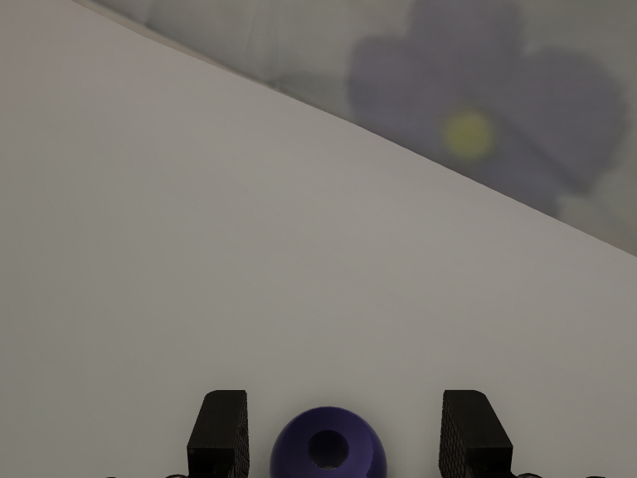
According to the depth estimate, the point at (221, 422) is 9.9 centimeters from the camera.
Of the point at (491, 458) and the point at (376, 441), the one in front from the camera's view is the point at (491, 458).
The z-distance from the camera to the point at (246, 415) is 10.9 centimeters.
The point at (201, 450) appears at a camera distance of 9.3 centimeters.
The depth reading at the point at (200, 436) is 9.5 centimeters.
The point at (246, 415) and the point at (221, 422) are 1.1 centimeters apart.
